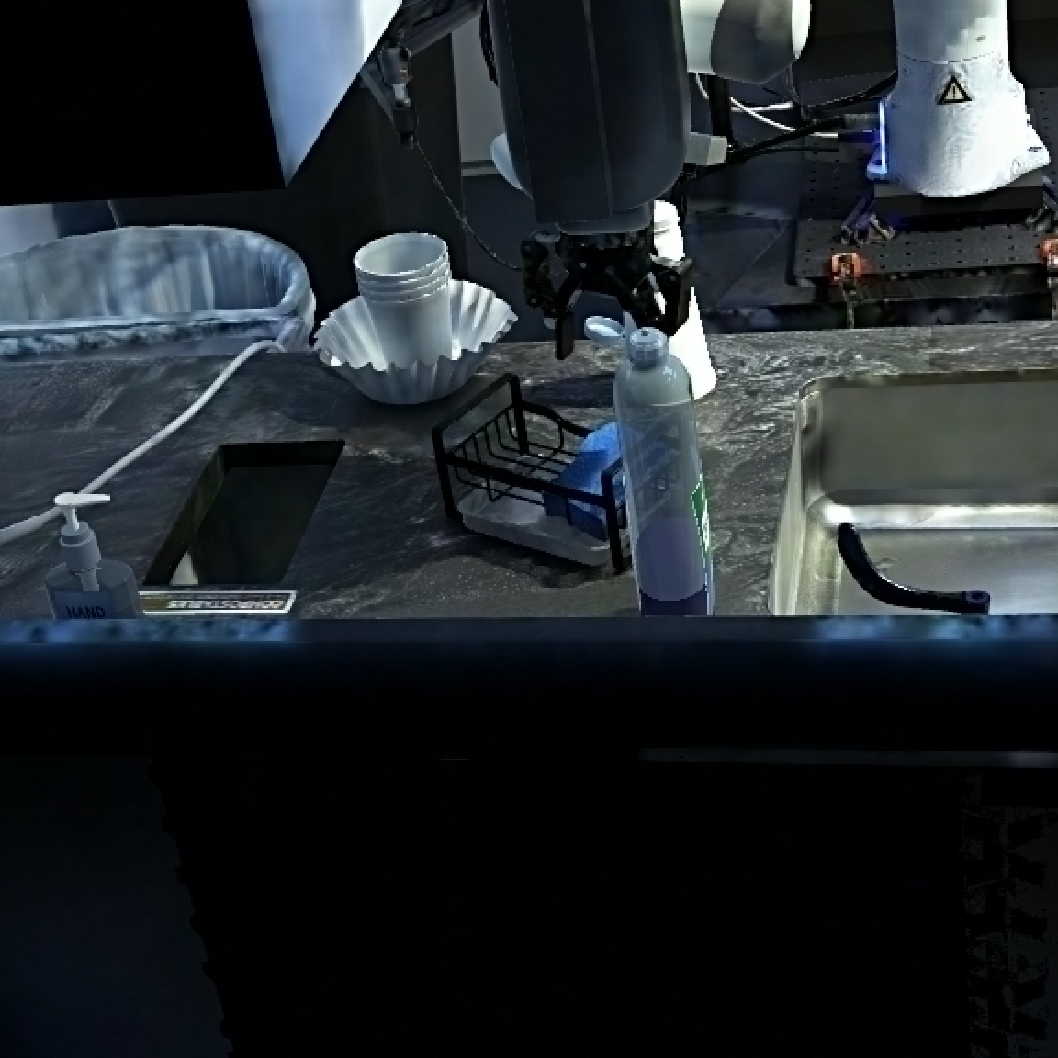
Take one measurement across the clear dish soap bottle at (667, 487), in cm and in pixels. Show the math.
True span: about 5.7 cm
Endpoints: (624, 492), (703, 483)
Span in pixels = sqrt((703 - 624)^2 + (492 - 483)^2) = 80 px
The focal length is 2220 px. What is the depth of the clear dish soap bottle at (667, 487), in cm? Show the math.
Depth = focal length * true span / span in pixels = 2220 * 5.7 / 80 = 158.2 cm
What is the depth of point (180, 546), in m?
1.989
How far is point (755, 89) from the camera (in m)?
2.760
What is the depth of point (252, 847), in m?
1.736
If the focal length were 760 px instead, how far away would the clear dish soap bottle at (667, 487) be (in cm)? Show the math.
Depth = focal length * true span / span in pixels = 760 * 5.7 / 80 = 54.1 cm
